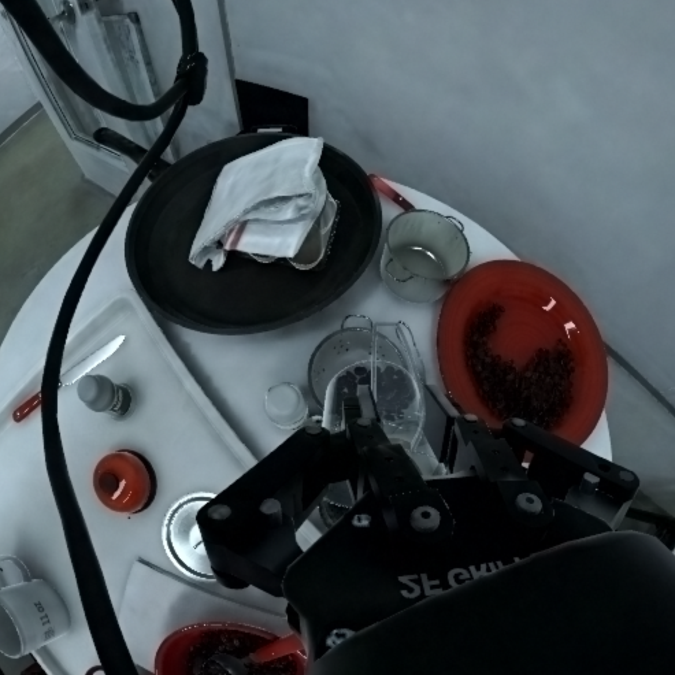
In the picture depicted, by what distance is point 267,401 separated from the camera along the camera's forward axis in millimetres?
283

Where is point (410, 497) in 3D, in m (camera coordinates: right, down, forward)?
(0.017, 0.036, 0.071)

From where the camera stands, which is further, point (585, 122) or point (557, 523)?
point (585, 122)

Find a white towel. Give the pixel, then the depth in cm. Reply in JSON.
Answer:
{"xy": [293, 196], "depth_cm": 32.2}

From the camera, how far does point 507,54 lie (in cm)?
29.9

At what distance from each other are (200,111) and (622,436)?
1.533m

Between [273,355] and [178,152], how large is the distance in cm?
102.1

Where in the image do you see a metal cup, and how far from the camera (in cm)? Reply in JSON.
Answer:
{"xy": [423, 253], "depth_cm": 43.0}

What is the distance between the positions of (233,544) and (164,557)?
316mm

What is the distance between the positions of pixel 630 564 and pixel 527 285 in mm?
448

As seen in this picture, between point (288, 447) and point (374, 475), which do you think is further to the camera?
point (288, 447)

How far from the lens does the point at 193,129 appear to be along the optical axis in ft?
2.721

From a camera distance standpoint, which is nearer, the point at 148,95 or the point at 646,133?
the point at 646,133

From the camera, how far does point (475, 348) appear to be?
38.2 centimetres

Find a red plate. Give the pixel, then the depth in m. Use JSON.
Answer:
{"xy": [546, 315], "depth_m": 0.408}

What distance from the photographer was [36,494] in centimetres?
27.8

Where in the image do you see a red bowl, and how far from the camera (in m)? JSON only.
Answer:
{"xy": [170, 672], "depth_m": 0.192}

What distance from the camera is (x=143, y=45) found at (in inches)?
22.55

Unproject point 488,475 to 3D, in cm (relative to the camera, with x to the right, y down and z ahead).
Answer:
(4.0, 3.7, 8.1)

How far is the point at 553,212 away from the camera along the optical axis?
0.457 m

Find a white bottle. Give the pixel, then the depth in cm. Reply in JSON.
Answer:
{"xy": [288, 416], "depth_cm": 28.5}

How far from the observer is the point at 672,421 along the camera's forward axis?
569 mm

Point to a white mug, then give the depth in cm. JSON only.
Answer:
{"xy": [51, 611], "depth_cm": 20.2}
